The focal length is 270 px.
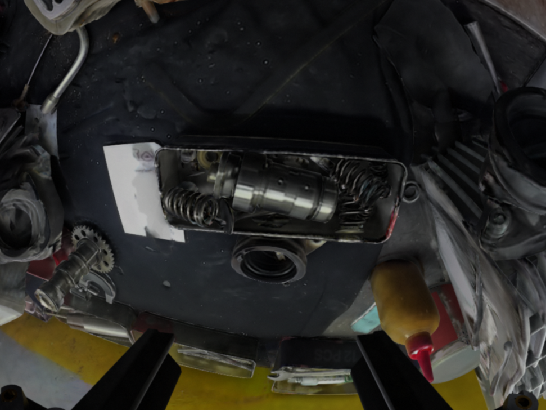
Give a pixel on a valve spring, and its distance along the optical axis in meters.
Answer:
[197, 196], 0.175 meters

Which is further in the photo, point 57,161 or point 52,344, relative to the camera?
point 52,344

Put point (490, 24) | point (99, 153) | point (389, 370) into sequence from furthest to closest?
point (99, 153) → point (490, 24) → point (389, 370)

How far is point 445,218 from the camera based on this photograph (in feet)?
0.545

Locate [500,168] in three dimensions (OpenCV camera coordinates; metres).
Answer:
(0.083, -0.013, 0.072)

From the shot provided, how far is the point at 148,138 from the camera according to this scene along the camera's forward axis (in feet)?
0.660

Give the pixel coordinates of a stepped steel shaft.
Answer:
(256, 179)

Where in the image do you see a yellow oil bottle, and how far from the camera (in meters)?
(416, 302), 0.189 meters

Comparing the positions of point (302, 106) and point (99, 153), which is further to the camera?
point (99, 153)

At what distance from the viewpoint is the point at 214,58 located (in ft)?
0.554

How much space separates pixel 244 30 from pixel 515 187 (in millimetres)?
181

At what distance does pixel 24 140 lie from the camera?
0.545 ft

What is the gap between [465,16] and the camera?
0.132 m

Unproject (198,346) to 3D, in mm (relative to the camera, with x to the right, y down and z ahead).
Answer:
(-92, 175, 289)

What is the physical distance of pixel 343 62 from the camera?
0.539 feet

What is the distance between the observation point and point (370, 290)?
26.6 cm

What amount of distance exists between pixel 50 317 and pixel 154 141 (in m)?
0.422

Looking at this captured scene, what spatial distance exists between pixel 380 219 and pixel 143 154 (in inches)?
8.05

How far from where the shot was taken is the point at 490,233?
76mm

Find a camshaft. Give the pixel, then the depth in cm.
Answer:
[63,281], 19.7 cm

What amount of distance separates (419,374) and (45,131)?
34.1 centimetres
